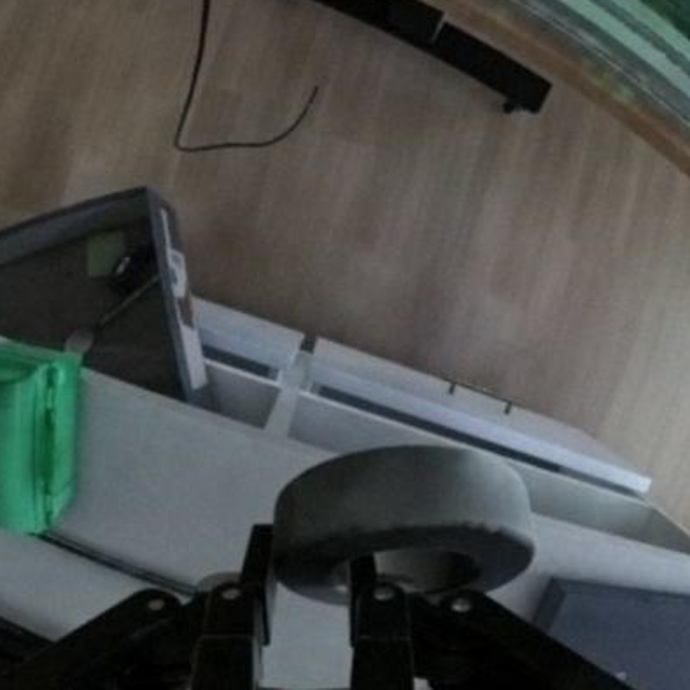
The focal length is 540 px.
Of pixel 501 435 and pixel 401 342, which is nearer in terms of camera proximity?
pixel 501 435

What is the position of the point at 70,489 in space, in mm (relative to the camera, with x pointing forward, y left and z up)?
(411, 238, -122)

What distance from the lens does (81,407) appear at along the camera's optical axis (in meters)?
0.410

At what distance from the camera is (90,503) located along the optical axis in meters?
0.421

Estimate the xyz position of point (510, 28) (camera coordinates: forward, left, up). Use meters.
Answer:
(0.275, -0.100, 0.191)

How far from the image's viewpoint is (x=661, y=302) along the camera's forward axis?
1022 mm

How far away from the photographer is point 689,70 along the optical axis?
251 mm

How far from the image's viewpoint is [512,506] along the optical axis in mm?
134

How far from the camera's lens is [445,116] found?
0.965 metres

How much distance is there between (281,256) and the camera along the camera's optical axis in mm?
996

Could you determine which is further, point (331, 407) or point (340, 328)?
point (340, 328)

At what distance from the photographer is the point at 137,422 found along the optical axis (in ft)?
1.353

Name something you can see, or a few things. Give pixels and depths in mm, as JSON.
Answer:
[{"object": "green storage box", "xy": [4, 456], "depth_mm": 317}]

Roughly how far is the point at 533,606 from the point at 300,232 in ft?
2.488

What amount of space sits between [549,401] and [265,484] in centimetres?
78.9

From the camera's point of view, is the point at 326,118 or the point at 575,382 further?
the point at 575,382

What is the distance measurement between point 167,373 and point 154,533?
8.97 inches

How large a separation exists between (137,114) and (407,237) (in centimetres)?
58.6
